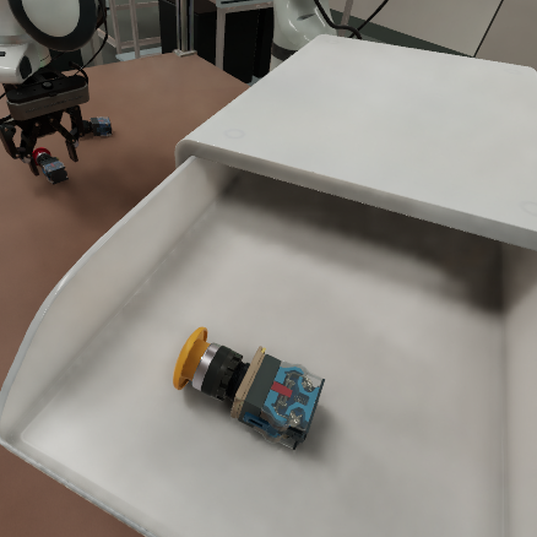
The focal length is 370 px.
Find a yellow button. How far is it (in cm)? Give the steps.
Location: (282, 415)
Edge pixels: (180, 350), (312, 416)
Size in the image = √((312 - 180)² + (416 - 350)²) = 148 px
True size ≈ 7.6 cm
Depth = focal length × true size / size in the image = 370 × 7.6 / 148 = 19.0 cm
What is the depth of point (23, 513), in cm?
36.5
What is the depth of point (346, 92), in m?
0.351
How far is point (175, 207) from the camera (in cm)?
28.5
